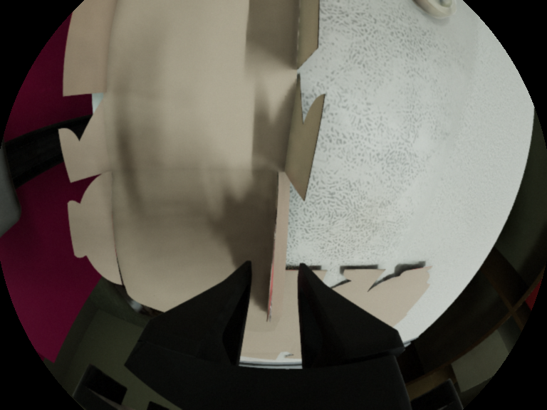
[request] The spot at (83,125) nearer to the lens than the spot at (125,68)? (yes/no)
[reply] no
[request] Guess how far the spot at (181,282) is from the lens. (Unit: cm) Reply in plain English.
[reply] The spot at (181,282) sits about 15.5 centimetres away.
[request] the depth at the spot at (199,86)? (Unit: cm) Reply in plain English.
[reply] Maybe 11.9 centimetres.
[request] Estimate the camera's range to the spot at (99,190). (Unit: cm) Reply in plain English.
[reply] 13.8 centimetres from the camera.
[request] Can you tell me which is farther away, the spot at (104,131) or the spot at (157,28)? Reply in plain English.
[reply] The spot at (104,131) is further away.
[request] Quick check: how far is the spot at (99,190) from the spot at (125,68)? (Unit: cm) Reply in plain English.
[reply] Best guess: 12.0 centimetres.
